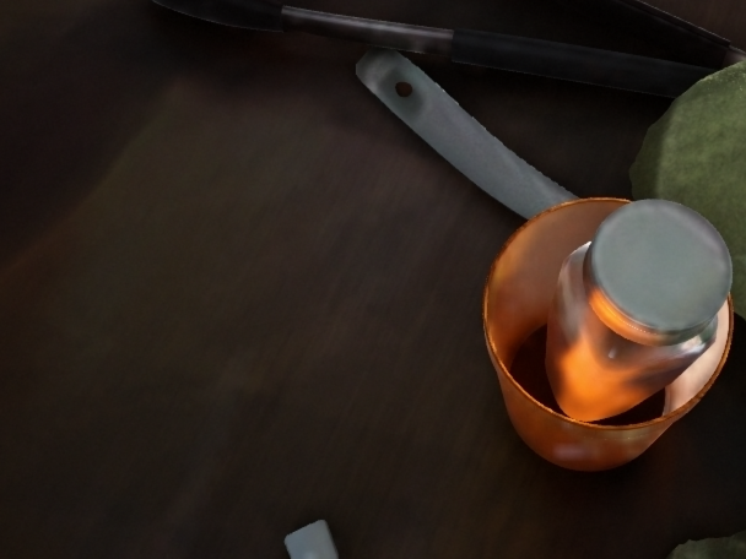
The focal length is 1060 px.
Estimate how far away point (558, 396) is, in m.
0.383
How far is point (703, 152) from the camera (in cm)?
38.3
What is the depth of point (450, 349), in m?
0.410
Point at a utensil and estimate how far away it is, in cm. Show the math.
Position in the image: (448, 129)
Endpoints: (445, 160), (477, 121)
Apparent size = √((477 - 445)² + (160 - 121)²) = 50 px
True size ≈ 2.1 cm
Distance from the camera = focal length × true size / apparent size = 1060 × 2.1 / 50 = 44.5 cm
